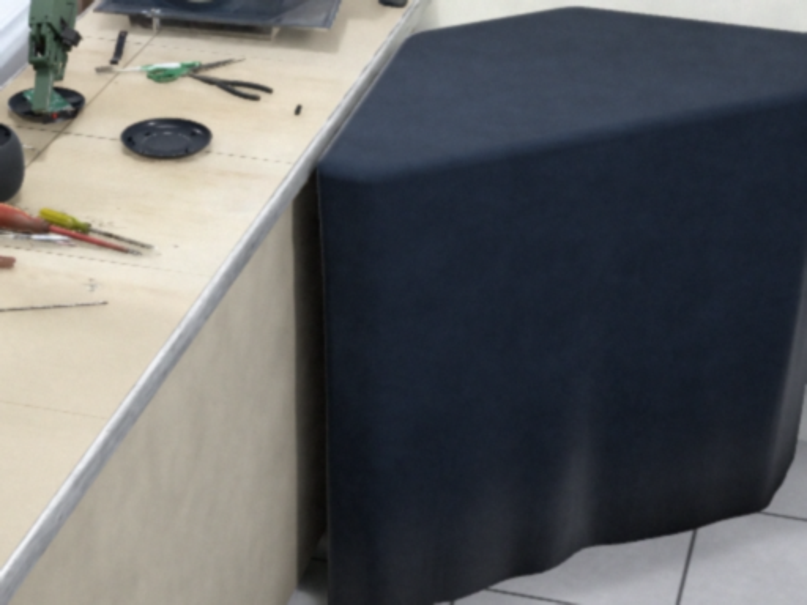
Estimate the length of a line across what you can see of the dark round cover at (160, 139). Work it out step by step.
True size ≈ 14.9 cm
Opposite edges: (119, 139), (210, 139)
Size in pixels = 210 - 119 = 91 px
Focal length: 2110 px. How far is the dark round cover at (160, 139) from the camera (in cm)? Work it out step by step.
Depth = focal length * true size / size in pixels = 2110 * 14.9 / 91 = 345.5 cm
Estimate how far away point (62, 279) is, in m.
3.048
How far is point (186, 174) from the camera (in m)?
3.369
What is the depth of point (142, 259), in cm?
311.0
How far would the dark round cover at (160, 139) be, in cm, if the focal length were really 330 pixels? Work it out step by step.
Depth = focal length * true size / size in pixels = 330 * 14.9 / 91 = 54.0 cm
